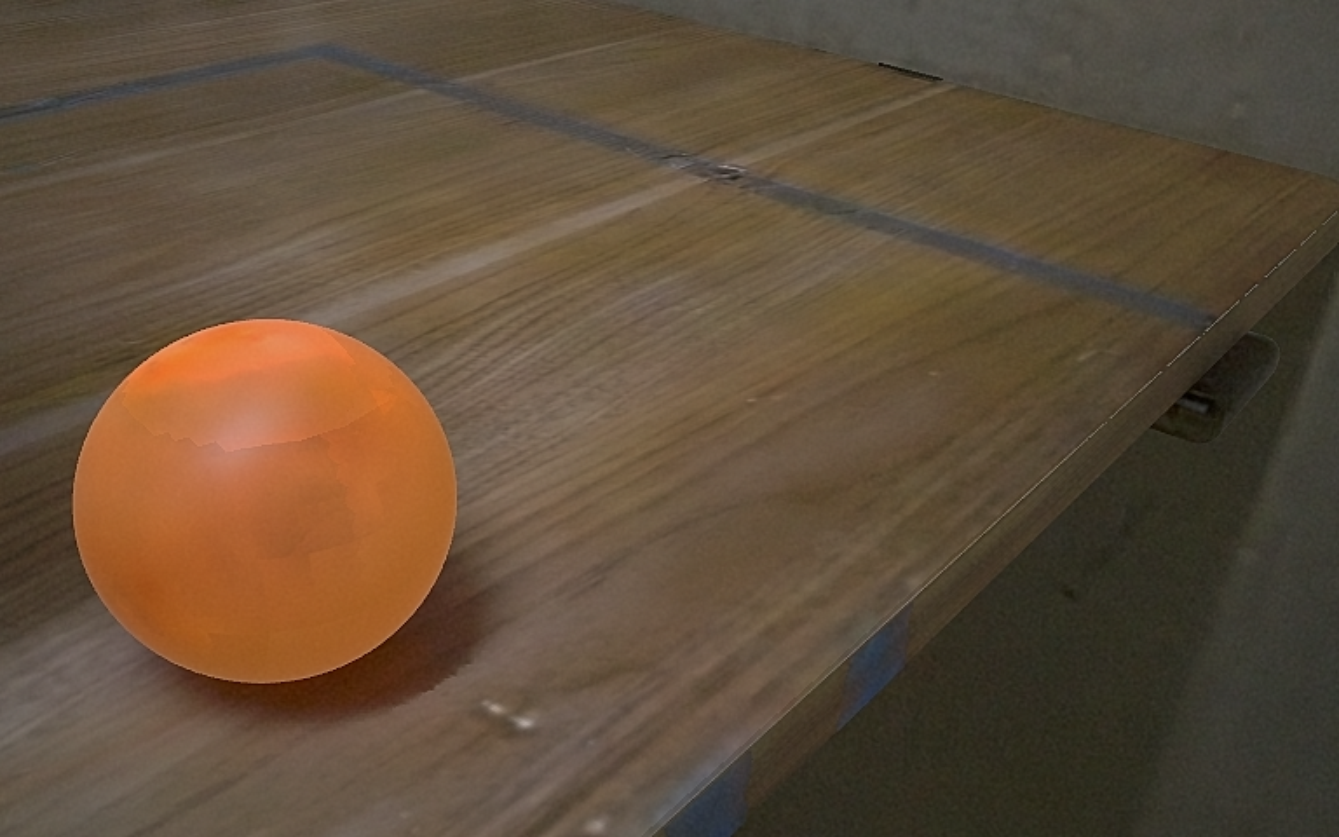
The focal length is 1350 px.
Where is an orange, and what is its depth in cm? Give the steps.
Location: (227, 476)
Edges: (73, 501), (456, 501)
Span in pixels = 456 - 73 = 383 px
Physical span: about 7.2 cm
Depth = focal length * physical span / span in pixels = 1350 * 7.2 / 383 = 25.4 cm
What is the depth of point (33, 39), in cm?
71.4
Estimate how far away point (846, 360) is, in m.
0.443
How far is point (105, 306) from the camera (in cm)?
44.2
